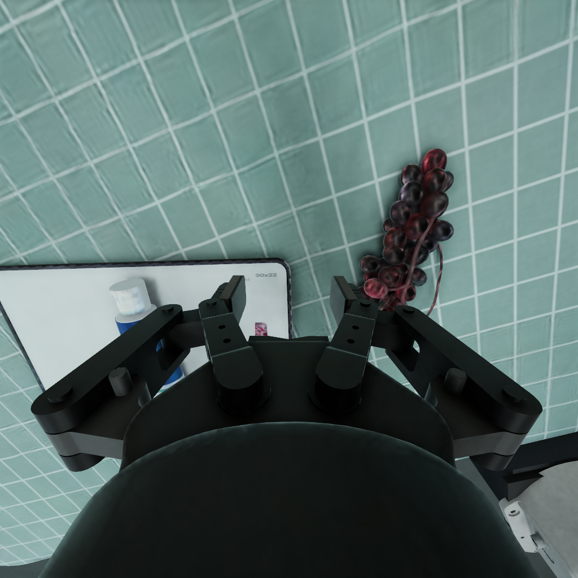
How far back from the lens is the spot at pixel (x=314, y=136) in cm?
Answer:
Maybe 19.5 cm.
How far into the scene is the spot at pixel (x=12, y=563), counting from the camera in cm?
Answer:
That's 43.7 cm.
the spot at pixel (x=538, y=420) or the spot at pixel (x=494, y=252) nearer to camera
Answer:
The spot at pixel (x=494, y=252) is in front.
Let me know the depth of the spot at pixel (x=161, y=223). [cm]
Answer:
Roughly 22.0 cm from the viewpoint.
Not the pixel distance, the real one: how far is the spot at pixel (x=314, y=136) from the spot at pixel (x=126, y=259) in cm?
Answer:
The distance is about 20.9 cm.
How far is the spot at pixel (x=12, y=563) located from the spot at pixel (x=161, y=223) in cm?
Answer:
Roughly 72.6 cm.
